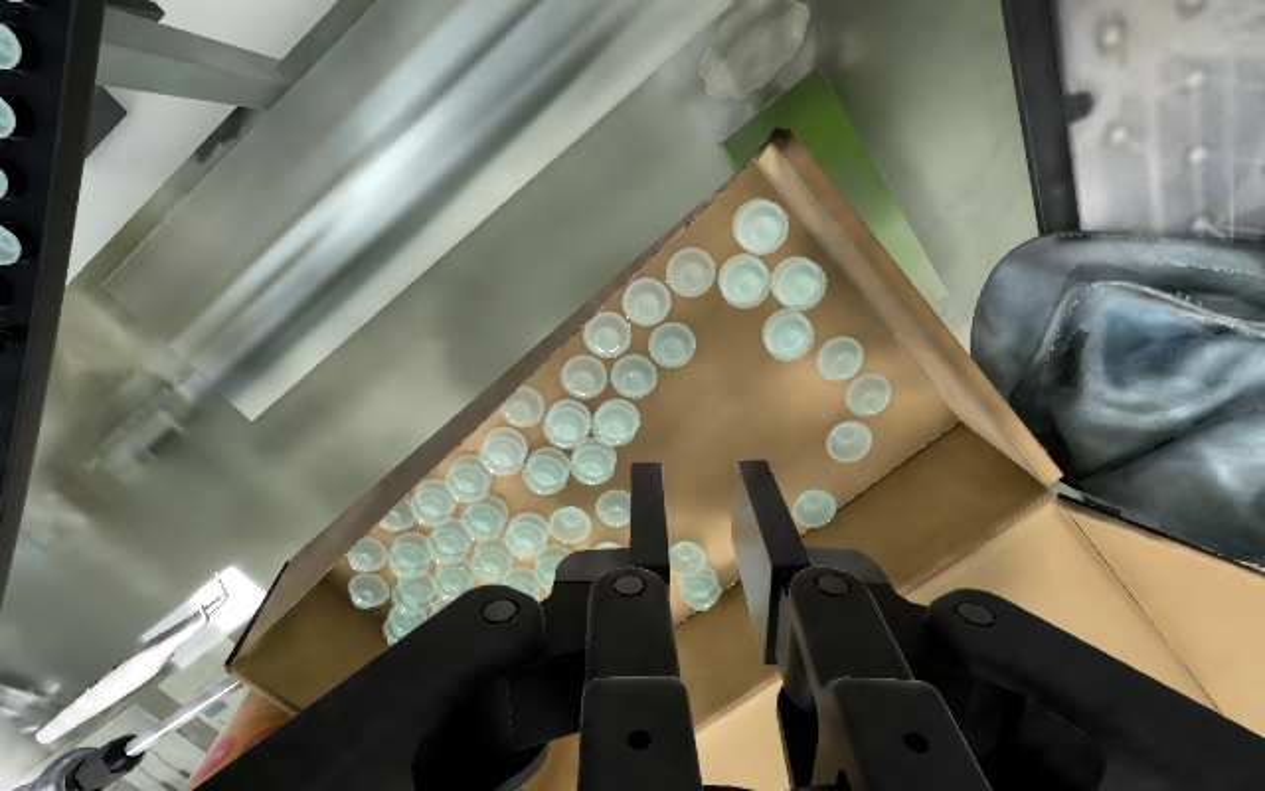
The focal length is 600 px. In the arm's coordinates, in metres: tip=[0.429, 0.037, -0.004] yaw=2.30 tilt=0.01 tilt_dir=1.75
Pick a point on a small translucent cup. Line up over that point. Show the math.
Small translucent cup: at (860, 396)
Going straight down, the gripper lands at: (679, 416)
Offset right in the picture ~ 0.053 m
Offset up in the picture ~ 0.008 m
Picture right, in the arm's axes = (cos(yaw), sin(yaw)) = (cos(2.30), sin(2.30)) = (-0.666, 0.746)
Picture up, in the arm's axes = (-sin(yaw), cos(yaw)) = (-0.746, -0.666)
Move = offset right * picture right + offset up * picture up = 0.053 * (-0.666, 0.746) + 0.008 * (-0.746, -0.666) = (-0.041, 0.034) m
New position = tip + move = (0.429, 0.037) + (-0.041, 0.034) = (0.388, 0.071) m
Distance to move = sqrt((-0.041)**2 + 0.034**2) = 0.053 m
Lined up already (within 0.02 m)? 0.053 >= 0.02, so no
